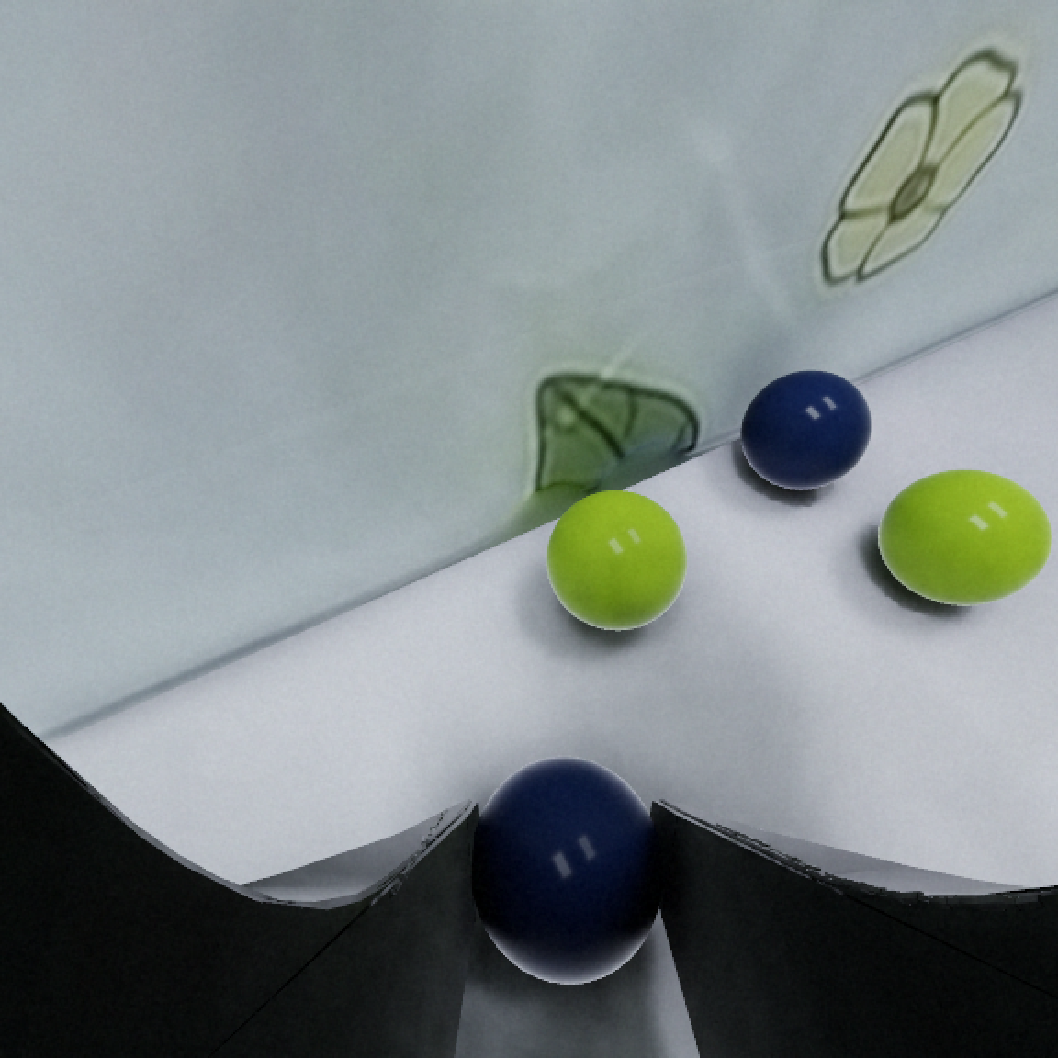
need width of the dark blue ball at (x=581, y=825)
1.2 inches
camera to the green ball at (x=978, y=548) distance pls
4.7 inches
How far is the dark blue ball at (x=581, y=825) from me, looking through this camera?
3.3 inches
